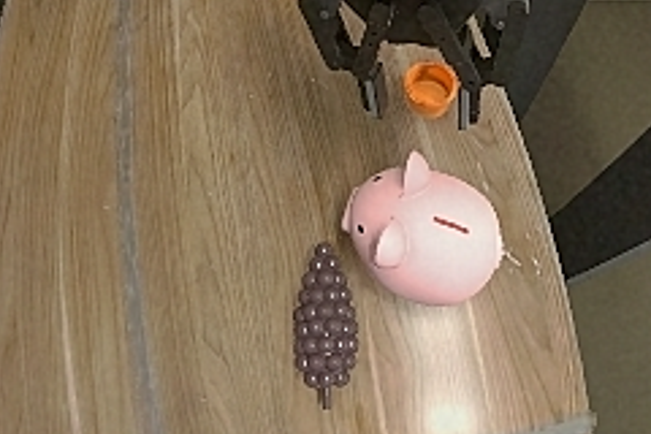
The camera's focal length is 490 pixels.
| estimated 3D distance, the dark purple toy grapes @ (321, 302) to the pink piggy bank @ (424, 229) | 119mm. |
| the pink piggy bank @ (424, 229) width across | 123mm. |
